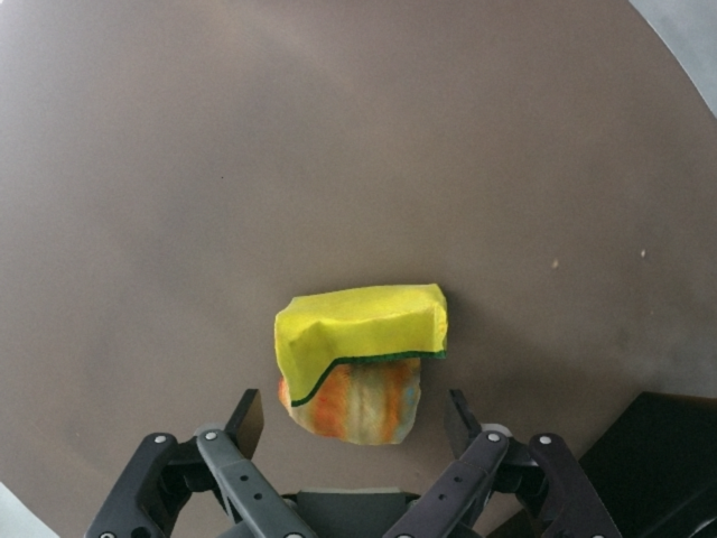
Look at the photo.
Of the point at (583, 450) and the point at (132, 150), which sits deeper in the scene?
the point at (583, 450)
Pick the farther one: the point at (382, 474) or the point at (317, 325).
the point at (382, 474)
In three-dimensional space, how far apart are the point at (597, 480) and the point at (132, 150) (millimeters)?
347 millimetres
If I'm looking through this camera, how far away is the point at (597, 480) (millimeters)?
157 millimetres
